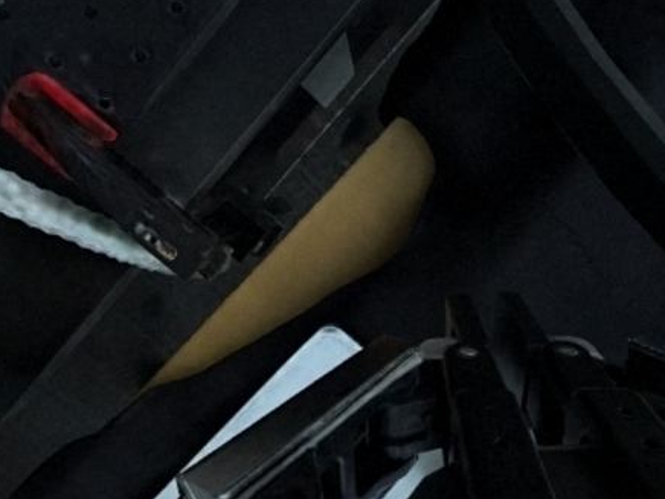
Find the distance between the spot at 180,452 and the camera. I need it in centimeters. 27cm
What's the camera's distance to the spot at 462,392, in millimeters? 99mm
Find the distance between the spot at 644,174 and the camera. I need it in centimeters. 3cm
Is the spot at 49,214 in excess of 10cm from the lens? yes
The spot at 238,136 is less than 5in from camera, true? no
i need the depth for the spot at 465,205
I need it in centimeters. 23cm
